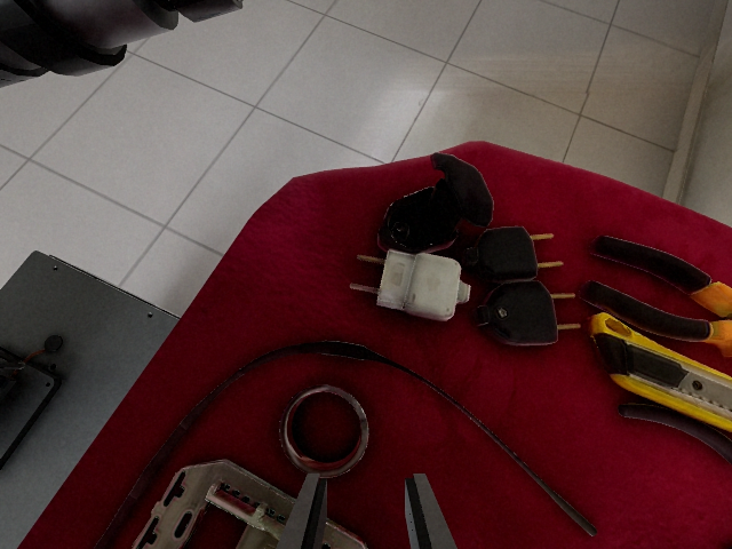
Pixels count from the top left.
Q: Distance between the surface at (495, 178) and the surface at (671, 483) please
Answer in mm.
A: 202mm
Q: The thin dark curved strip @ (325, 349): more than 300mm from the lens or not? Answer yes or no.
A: no
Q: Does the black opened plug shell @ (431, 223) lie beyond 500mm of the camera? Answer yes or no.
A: no
